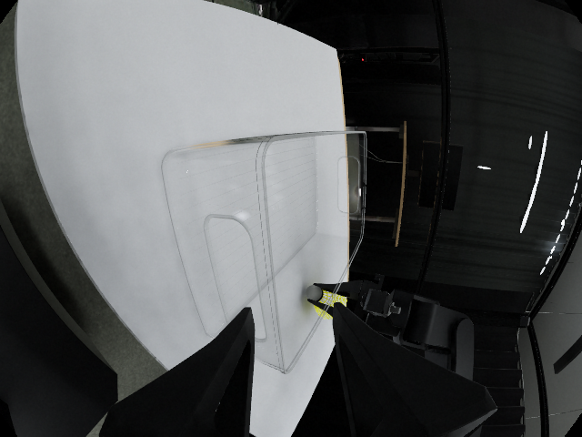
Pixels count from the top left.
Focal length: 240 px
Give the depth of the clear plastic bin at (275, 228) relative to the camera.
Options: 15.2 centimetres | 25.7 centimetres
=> 25.7 centimetres
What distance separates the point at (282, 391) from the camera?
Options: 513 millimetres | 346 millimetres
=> 346 millimetres
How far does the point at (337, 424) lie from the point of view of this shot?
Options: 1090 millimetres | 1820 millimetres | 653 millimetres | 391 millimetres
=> 1090 millimetres
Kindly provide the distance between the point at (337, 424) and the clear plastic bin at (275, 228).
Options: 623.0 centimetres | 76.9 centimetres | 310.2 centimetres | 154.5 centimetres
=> 154.5 centimetres
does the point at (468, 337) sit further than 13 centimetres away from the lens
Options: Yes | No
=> Yes
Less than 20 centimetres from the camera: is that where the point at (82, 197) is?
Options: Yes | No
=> Yes
